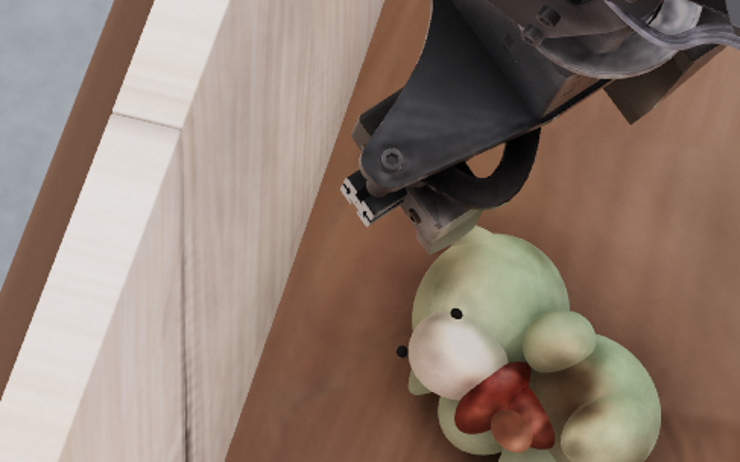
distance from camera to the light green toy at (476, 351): 76.3 cm.
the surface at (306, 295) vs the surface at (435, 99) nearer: The surface at (435, 99).
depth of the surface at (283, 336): 80.3 cm.
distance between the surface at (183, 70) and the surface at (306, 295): 14.0 cm.
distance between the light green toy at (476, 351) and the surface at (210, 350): 6.2 cm.
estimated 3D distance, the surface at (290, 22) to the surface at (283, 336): 9.1 cm.
